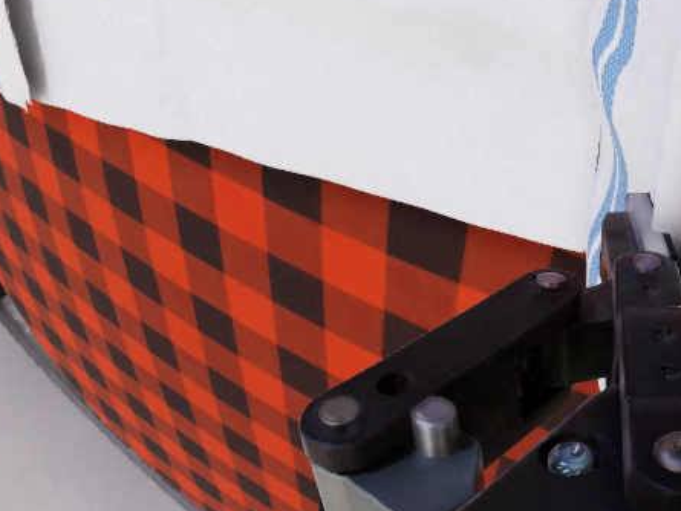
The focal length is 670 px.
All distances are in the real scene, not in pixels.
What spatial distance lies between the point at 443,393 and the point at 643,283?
43 mm

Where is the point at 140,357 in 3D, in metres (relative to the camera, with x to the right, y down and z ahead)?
(-0.193, 0.099, 0.625)

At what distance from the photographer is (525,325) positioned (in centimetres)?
10.6

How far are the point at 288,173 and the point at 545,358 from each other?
246 millimetres

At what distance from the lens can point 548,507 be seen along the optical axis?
0.073 metres

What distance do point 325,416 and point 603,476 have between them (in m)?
0.038

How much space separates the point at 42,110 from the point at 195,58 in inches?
8.86

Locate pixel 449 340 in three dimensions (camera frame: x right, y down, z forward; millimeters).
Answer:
(17, 14, 105)

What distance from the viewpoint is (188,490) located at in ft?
2.602

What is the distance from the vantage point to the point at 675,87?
0.111m

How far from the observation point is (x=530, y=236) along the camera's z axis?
0.263 m

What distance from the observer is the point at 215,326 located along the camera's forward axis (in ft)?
1.609

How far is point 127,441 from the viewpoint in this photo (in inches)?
32.86

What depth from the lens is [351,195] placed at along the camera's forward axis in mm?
327
